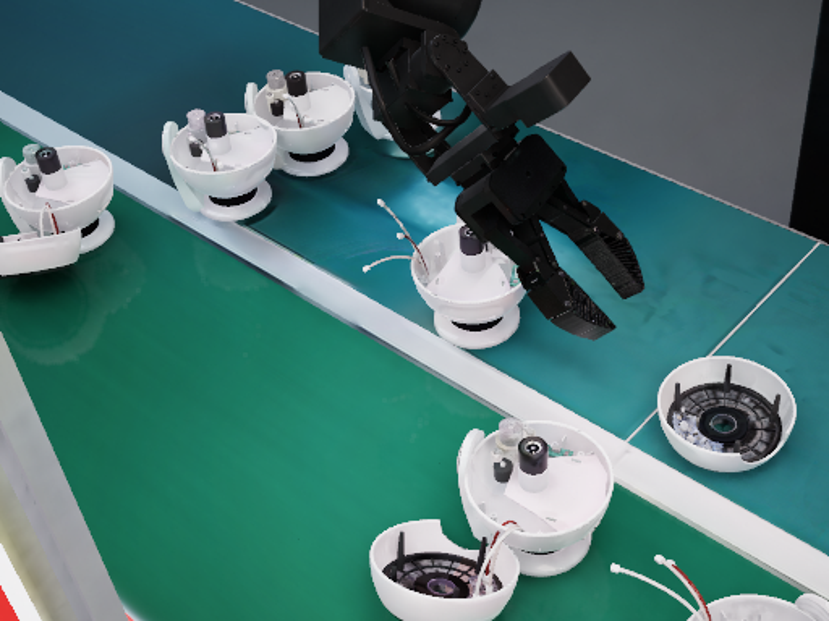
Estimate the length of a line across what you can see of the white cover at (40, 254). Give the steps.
Real span ~ 4.2 cm
Edges: (38, 234), (42, 272)
Apparent span = sqrt((42 - 38)**2 + (272 - 234)**2) = 38 px
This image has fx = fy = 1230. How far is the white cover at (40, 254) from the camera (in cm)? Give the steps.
Depth = focal length * real span / apparent span = 1230 * 4.2 / 38 = 135.9 cm
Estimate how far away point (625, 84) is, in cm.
286.2
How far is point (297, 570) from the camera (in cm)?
104.7
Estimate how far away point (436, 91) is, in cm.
97.0
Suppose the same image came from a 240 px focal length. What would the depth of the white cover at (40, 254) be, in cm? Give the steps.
Depth = focal length * real span / apparent span = 240 * 4.2 / 38 = 26.5 cm
